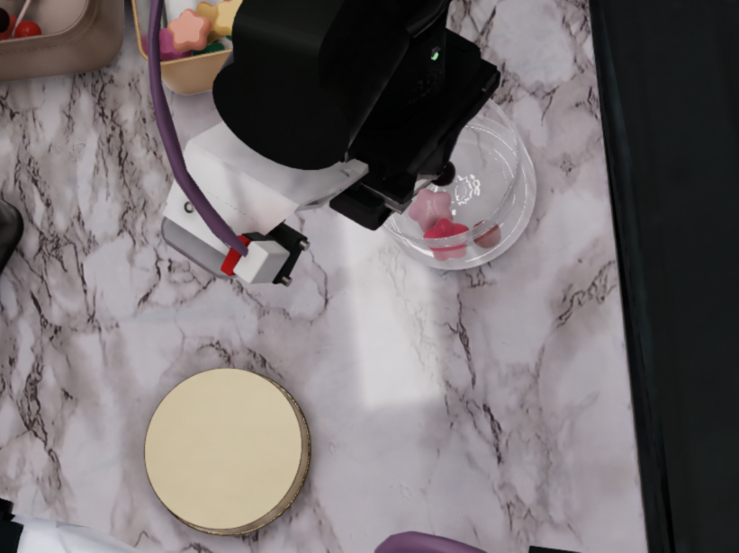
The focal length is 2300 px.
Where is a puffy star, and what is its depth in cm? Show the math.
Location: (191, 25)
Edges: (169, 32), (211, 27)
Size in the image = sqrt((211 - 169)**2 + (32 - 27)**2) = 42 px
Real size ~ 2.2 cm
Depth = focal length * real size / size in the image = 2300 * 2.2 / 42 = 120.5 cm
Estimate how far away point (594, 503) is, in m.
1.112
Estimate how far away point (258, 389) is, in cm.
114.9
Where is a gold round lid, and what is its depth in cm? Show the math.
Location: (216, 461)
Edges: (168, 510), (287, 391)
Size in the image = sqrt((287 - 168)**2 + (510 - 391)**2) = 168 px
Real size ~ 8.4 cm
Depth = focal length * real size / size in the image = 2300 * 8.4 / 168 = 115.0 cm
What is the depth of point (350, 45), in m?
0.854
